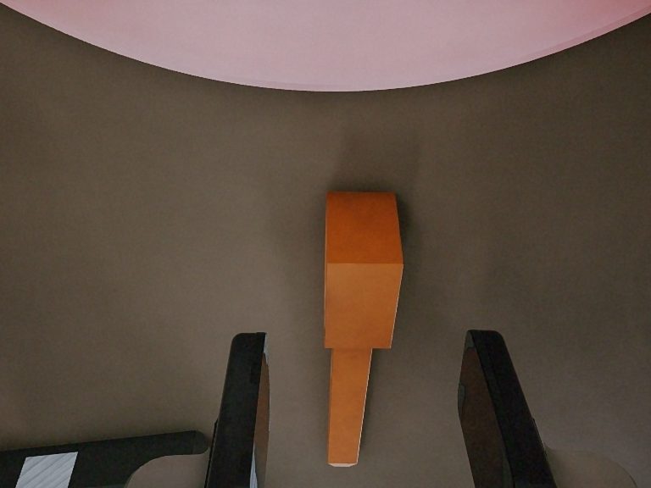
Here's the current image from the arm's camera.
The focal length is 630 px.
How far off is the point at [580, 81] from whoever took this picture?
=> 14.3cm
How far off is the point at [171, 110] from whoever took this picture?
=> 14.8cm
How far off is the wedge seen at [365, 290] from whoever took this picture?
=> 15.4cm
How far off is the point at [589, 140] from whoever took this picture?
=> 15.4cm
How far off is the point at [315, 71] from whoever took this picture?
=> 11.5cm
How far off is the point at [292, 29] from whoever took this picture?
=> 11.8cm
